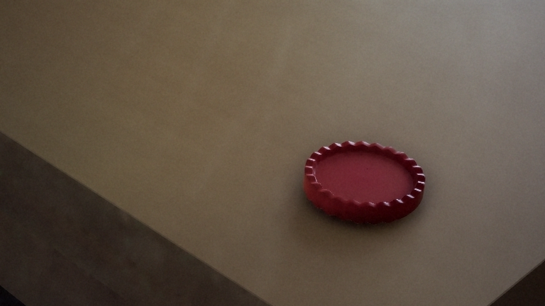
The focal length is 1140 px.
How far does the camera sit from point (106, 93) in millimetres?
365

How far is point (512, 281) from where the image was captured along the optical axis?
0.924 feet

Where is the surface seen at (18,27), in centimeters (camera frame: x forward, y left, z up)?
(40.6, 9.0, 4.5)

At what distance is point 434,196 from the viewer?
12.29 inches

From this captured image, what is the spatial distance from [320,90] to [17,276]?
151mm

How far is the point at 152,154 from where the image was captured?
0.34m

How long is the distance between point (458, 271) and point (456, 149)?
55 mm

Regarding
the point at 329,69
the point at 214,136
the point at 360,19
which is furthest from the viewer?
the point at 360,19

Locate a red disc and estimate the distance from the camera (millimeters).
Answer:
(380, 185), 311 millimeters

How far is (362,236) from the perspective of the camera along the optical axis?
29.9 cm

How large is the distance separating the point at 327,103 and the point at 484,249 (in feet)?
0.27

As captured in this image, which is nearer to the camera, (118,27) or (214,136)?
(214,136)

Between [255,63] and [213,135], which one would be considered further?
[255,63]

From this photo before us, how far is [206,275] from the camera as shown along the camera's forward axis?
0.29 metres

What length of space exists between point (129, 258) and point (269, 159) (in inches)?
1.93

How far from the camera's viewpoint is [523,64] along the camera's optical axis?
14.61 inches

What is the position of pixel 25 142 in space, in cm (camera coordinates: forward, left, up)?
(34.3, 7.4, 0.3)

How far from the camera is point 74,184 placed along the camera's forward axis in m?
0.33
